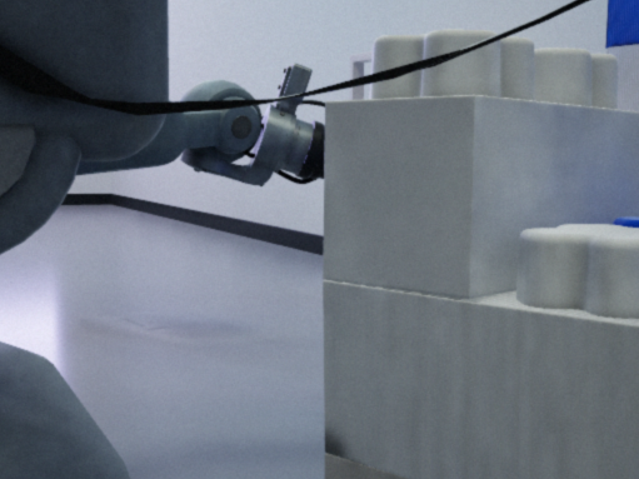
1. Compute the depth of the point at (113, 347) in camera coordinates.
6.3 ft
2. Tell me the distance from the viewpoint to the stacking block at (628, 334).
2.0 ft
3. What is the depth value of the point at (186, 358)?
6.0 ft
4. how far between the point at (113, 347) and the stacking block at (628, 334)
4.8 ft
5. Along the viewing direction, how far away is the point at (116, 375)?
5.5 ft
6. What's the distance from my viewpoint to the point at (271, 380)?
5.4 ft
